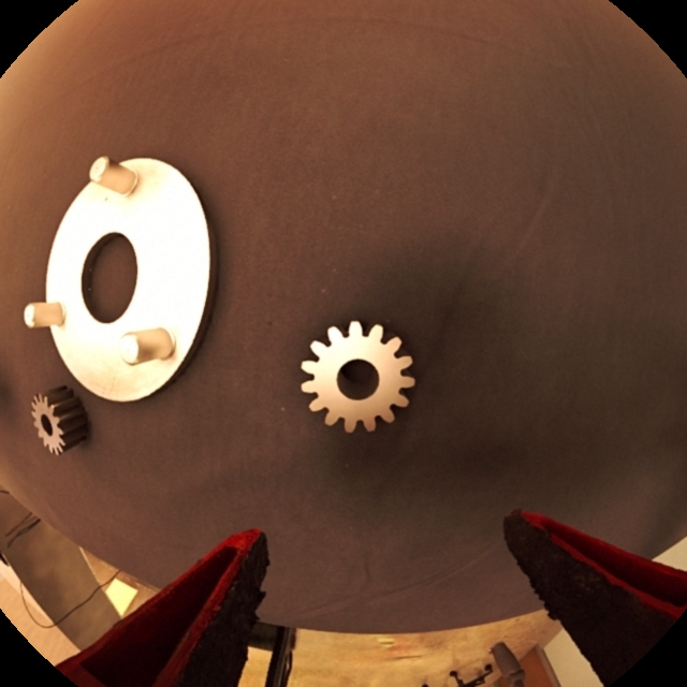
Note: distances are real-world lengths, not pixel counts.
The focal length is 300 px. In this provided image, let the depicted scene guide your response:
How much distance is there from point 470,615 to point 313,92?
0.372 meters

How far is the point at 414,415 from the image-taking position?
13.5cm

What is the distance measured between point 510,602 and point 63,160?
0.496 m

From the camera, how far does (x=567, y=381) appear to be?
5.11 inches

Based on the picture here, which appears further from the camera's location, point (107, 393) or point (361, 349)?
point (107, 393)

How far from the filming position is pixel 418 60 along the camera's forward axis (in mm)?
111

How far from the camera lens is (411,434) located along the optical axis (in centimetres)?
13.6

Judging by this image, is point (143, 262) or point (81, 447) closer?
point (143, 262)

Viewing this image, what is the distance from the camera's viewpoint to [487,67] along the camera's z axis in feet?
0.356

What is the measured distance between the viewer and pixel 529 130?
0.114 m

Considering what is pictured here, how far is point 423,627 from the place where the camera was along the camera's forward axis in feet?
0.515

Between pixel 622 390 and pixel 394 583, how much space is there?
0.192 meters

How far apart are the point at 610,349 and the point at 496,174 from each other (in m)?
0.119

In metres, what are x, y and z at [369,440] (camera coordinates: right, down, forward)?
(0.013, 0.046, 0.137)

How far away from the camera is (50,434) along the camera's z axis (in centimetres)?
12.3

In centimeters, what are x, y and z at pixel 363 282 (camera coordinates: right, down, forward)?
(0.9, -2.6, 12.8)
